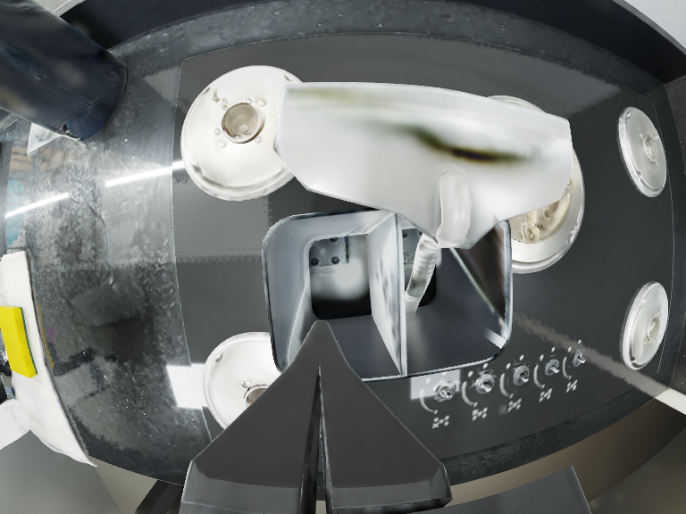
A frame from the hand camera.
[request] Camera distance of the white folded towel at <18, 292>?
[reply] 24.8 centimetres.
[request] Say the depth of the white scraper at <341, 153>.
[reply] 11.6 centimetres.
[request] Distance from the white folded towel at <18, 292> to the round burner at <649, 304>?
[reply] 90.8 centimetres.
